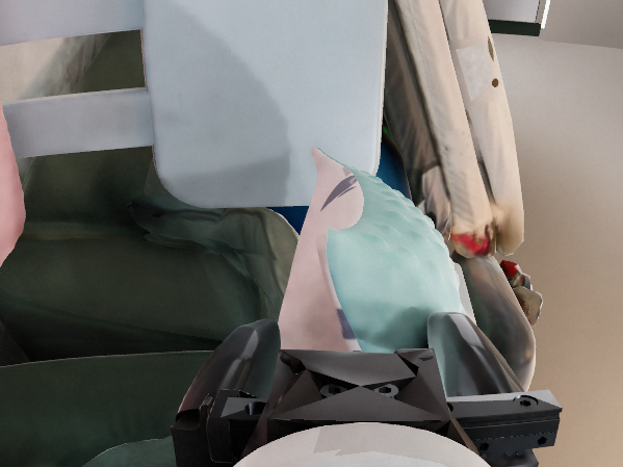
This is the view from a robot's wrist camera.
1. Which has the lower depth value, the point at (245,336) or the point at (178,172)?
The point at (245,336) is closer to the camera.
2. Along the viewing direction, how far away is the point at (412,162)?
Roughly 103.5 cm from the viewpoint.
3. Which one's further back, the point at (329,435) or the point at (130,82)?
That's the point at (130,82).
